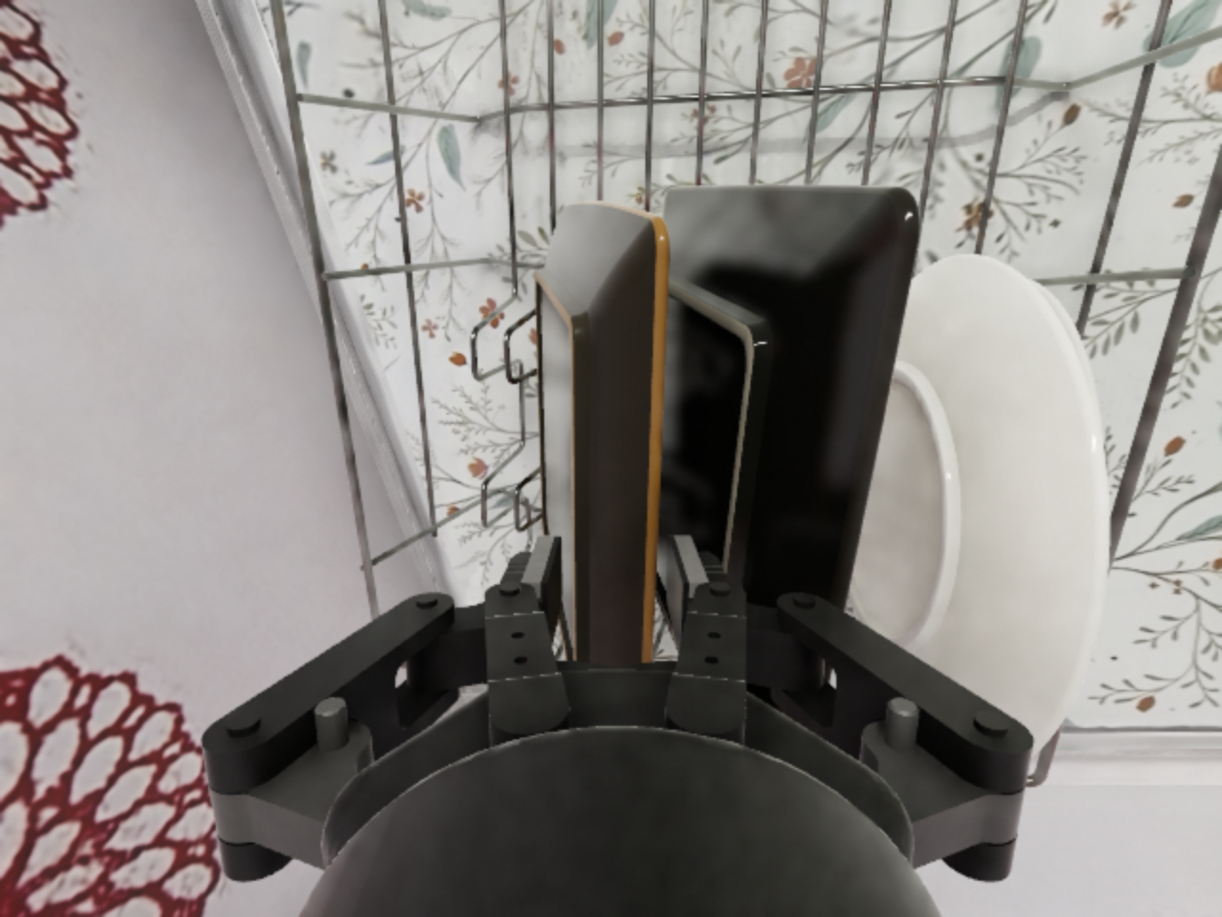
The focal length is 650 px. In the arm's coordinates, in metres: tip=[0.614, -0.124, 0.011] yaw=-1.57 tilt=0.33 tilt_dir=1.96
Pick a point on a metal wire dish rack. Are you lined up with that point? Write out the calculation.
Metal wire dish rack: pixel (1201, 239)
Spot straight below the gripper: (617, 567)
Error right in the image ≈ 0.159 m
Error up in the image ≈ 0.093 m
Image right, in the arm's axes = (cos(yaw), sin(yaw)) = (cos(-1.57), sin(-1.57)) = (0.001, -1.000)
Image up, in the arm's axes = (-sin(yaw), cos(yaw)) = (1.000, 0.001)
Move = error right × image right + error up × image up = 0.159 × (0.001, -1.000) + 0.093 × (1.000, 0.001) = (0.093, -0.159) m
New position = tip + move = (0.614, -0.124) + (0.093, -0.159) = (0.707, -0.283) m
Length of the move = √(0.093² + (-0.159)²) = 0.184 m
Lined up (within 0.02 m)? 0.184 ≥ 0.02, so no
